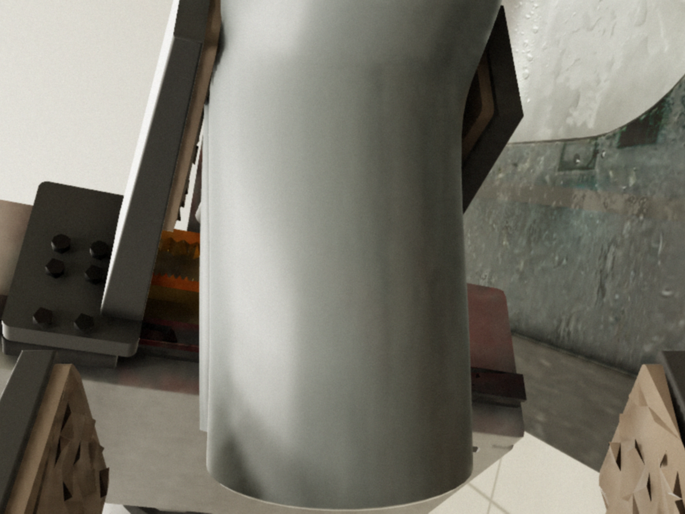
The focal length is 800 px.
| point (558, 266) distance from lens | 42 cm |
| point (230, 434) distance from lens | 10 cm |
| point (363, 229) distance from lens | 10 cm |
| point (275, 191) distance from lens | 10 cm |
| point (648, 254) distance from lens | 35 cm |
